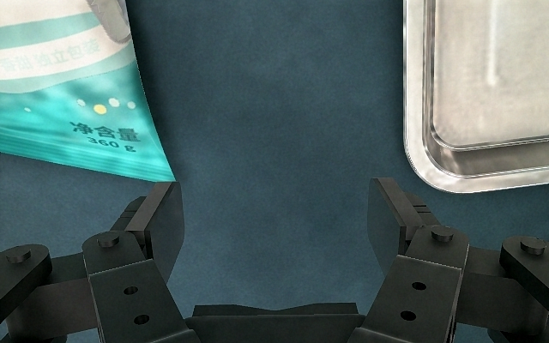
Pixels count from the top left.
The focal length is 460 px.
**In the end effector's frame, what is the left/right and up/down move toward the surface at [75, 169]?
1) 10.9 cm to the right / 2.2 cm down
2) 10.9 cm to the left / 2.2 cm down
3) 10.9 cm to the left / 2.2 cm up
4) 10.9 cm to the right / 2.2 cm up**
2) 10.9 cm to the left / 2.2 cm down

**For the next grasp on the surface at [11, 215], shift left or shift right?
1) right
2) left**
2) left

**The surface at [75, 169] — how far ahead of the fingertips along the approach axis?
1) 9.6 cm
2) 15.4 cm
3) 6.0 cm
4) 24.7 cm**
1) 9.6 cm

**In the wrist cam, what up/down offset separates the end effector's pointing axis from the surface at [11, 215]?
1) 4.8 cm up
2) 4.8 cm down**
2) 4.8 cm down

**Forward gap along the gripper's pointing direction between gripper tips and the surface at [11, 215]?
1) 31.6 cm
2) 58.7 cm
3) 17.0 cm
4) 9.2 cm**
4) 9.2 cm

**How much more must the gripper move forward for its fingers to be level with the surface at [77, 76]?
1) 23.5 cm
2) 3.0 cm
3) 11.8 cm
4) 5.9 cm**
4) 5.9 cm

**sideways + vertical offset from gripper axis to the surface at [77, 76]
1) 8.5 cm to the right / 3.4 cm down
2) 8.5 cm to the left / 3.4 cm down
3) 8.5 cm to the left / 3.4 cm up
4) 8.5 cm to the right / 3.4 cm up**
3) 8.5 cm to the left / 3.4 cm up

